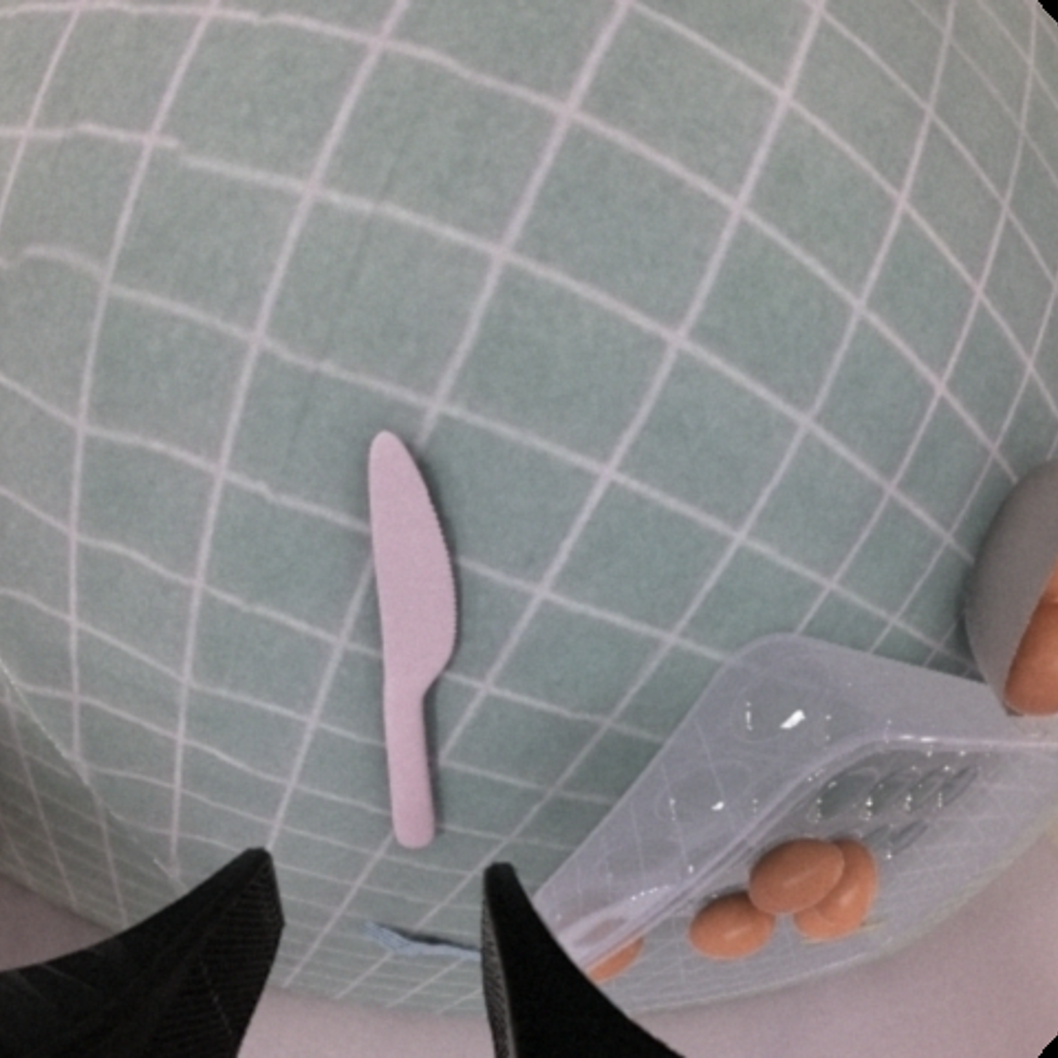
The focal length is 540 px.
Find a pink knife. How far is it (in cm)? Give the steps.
Pixel: (417, 589)
Endpoints: (383, 641), (453, 636)
Size in pixels = √((453 - 383)² + (641 - 636)²) = 70 px
Real size ≈ 2.0 cm
Depth = focal length · real size / size in pixels = 540 · 2.0 / 70 = 15.4 cm
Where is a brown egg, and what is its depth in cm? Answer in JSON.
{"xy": [1056, 653], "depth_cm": 10.0}
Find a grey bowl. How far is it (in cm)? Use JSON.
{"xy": [1017, 578], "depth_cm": 11.5}
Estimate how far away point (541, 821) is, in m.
0.202
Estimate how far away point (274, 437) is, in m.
0.131
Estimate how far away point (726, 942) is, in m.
0.205
